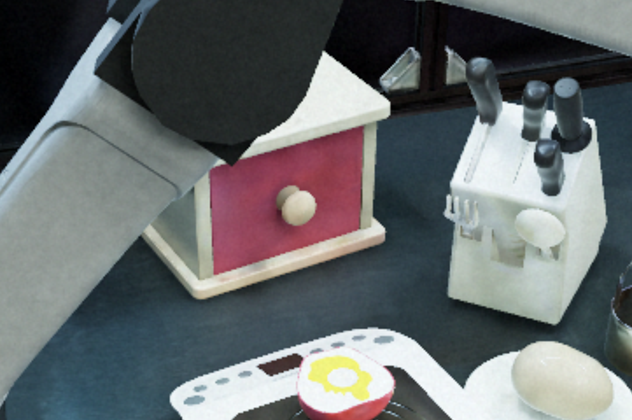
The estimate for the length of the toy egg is 6.0 cm.
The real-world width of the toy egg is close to 4.0 cm.
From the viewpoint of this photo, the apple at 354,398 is 73.9 cm away.
